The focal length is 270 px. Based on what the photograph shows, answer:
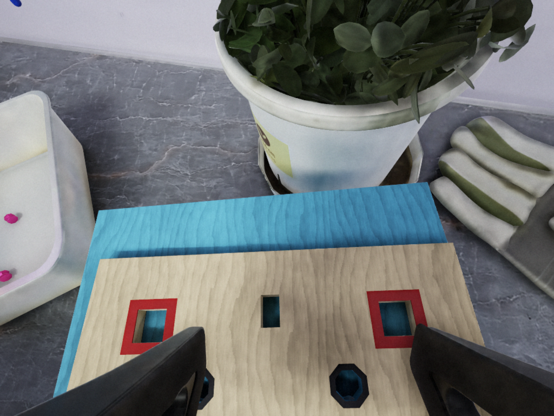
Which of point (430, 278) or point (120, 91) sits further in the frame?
point (120, 91)

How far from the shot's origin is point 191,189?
0.294 meters

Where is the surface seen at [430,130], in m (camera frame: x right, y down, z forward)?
(0.170, -0.085, 0.300)

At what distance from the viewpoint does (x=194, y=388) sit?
0.067 m

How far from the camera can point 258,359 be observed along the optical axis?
9.9 centimetres

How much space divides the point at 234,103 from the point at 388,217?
27.5 centimetres

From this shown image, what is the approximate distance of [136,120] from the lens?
343 millimetres

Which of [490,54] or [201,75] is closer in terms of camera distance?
[490,54]

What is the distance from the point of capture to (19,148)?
30.9cm

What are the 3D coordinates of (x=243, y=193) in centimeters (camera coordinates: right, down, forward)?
(-3.6, -1.6, 28.7)

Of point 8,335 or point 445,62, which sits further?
point 8,335

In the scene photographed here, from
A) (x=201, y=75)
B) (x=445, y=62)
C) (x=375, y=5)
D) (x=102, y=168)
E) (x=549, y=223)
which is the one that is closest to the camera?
(x=445, y=62)

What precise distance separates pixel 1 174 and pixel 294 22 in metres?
0.376

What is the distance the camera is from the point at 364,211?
0.419 feet

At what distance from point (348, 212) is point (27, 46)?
58.2 centimetres

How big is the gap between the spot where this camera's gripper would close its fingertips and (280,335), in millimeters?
28

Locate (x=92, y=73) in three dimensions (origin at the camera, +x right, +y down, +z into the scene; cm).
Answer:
(-26.5, -19.2, 38.8)

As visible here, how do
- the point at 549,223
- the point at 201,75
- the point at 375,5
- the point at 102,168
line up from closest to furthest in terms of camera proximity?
the point at 375,5 < the point at 549,223 < the point at 102,168 < the point at 201,75

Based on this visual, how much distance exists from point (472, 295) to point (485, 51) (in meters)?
0.187

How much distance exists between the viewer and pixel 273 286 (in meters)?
0.110

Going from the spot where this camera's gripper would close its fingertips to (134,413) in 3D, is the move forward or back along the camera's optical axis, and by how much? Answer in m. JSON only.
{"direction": "back", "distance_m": 0.036}

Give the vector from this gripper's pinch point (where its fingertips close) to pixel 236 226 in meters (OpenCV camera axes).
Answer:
(-0.028, -0.031, 0.053)

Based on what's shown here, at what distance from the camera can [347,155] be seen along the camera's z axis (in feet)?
0.593

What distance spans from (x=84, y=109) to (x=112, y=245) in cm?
32.5

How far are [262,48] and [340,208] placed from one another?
81 mm

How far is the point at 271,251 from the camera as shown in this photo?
11.6 cm

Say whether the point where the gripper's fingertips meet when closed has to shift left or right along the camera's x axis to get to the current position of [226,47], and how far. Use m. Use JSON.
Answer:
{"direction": "left", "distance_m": 0.036}
